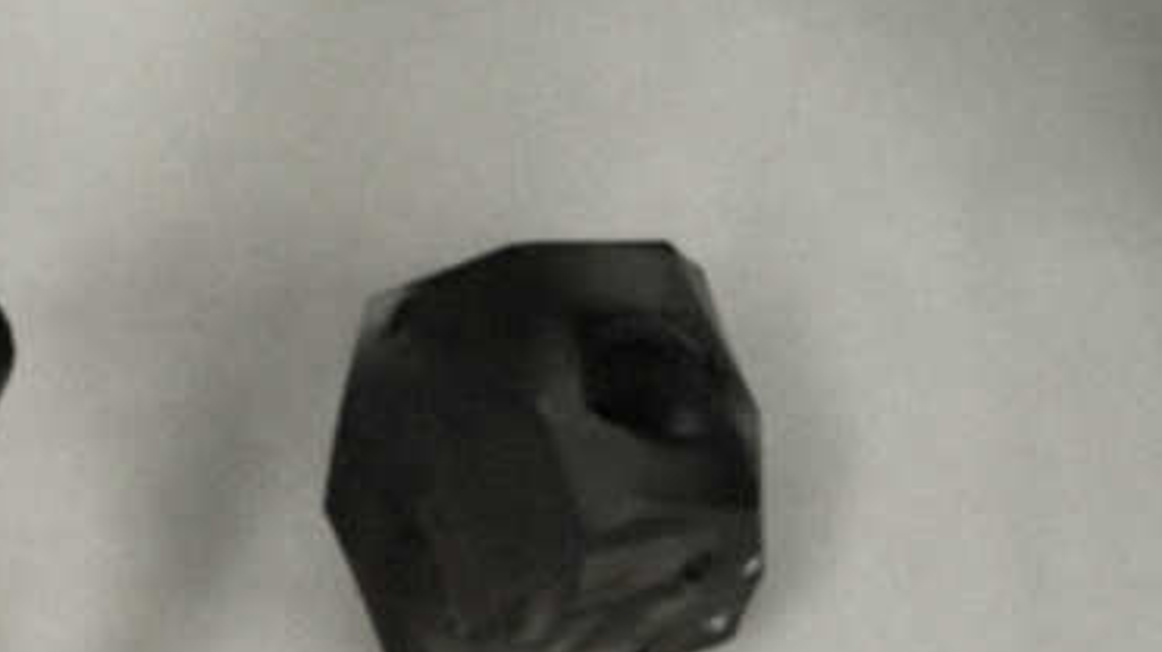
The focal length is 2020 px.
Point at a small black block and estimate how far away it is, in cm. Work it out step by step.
Position in the image: (624, 525)
Opposite edges: (348, 565), (754, 402)
Apparent size = √((754 - 348)² + (565 - 402)²) = 437 px
True size ≈ 6.4 cm
Depth = focal length × true size / apparent size = 2020 × 6.4 / 437 = 29.6 cm
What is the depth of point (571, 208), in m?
0.376
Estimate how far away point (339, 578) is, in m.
0.334
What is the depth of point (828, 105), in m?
0.389
